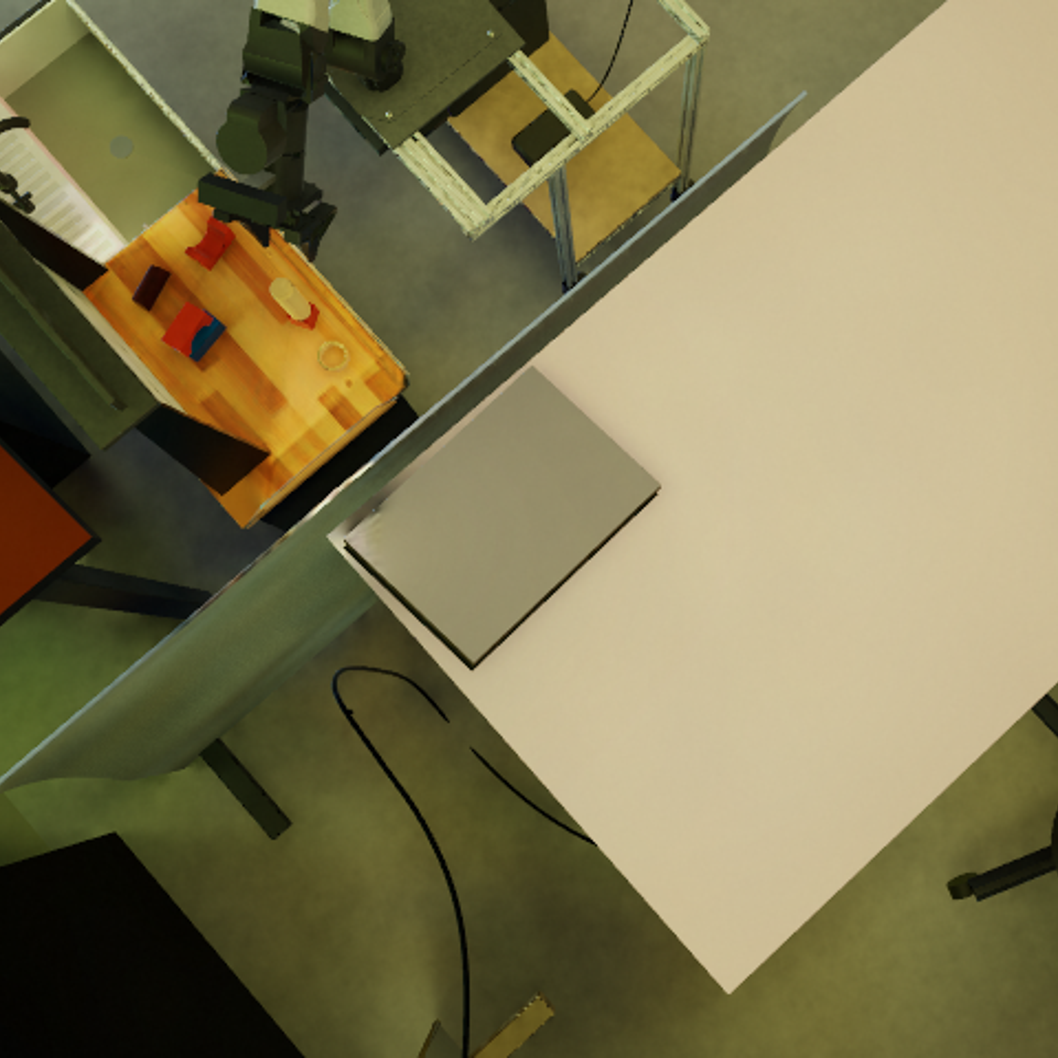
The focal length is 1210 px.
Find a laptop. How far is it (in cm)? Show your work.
Pixel: (523, 481)
Edge pixels: (405, 607), (597, 425)
Span in pixels = sqrt((597 - 405)^2 + (607 - 425)^2) = 265 px
Actual span ≈ 30.8 cm
Depth = focal length * actual span / span in pixels = 1210 * 30.8 / 265 = 140.6 cm
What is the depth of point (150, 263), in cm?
162.5
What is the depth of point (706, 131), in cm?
223.2
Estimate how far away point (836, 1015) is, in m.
2.05
